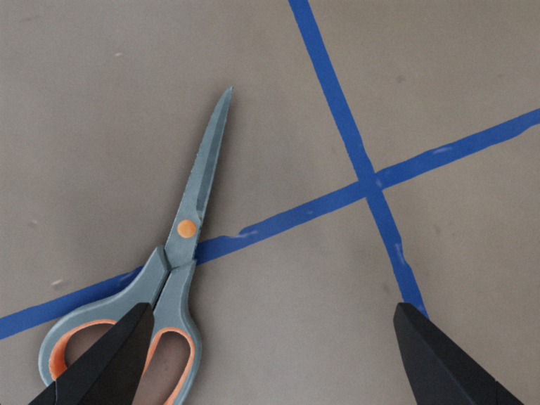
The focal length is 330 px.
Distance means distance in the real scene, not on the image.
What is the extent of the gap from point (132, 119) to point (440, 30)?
18.4cm

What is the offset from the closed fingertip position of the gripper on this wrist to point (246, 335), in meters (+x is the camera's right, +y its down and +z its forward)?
(-0.015, 0.036, 0.070)

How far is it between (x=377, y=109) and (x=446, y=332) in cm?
13.6

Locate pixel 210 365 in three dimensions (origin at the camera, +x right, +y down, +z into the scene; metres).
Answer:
(-0.034, 0.093, 0.188)

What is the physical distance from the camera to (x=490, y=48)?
0.636 ft

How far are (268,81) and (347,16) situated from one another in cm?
5.9

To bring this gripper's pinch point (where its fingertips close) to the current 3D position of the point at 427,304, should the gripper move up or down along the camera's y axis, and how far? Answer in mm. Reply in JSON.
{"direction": "down", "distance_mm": 20}

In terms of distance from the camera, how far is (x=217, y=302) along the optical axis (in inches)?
7.39

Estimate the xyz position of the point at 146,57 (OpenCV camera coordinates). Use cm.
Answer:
(-6.9, -8.1, 18.6)

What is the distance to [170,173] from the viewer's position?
186mm

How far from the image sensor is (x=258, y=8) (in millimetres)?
188

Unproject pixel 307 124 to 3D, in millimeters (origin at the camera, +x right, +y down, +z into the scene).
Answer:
(22, -45, 189)

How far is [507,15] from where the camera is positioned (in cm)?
19.4

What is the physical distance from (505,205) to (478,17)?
4.37 inches

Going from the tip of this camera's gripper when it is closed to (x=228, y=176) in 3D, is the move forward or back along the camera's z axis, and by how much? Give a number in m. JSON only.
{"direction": "forward", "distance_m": 0.069}

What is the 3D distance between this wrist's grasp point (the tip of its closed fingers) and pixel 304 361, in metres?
0.090

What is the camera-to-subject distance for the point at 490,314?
19.4cm

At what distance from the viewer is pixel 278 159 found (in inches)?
7.44

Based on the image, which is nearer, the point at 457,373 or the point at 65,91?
the point at 457,373

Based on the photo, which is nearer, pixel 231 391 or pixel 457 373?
pixel 457 373

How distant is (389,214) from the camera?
0.628ft

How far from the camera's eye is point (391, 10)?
0.628 ft

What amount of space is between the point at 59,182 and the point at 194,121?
8.2cm

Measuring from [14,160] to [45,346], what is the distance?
0.102m
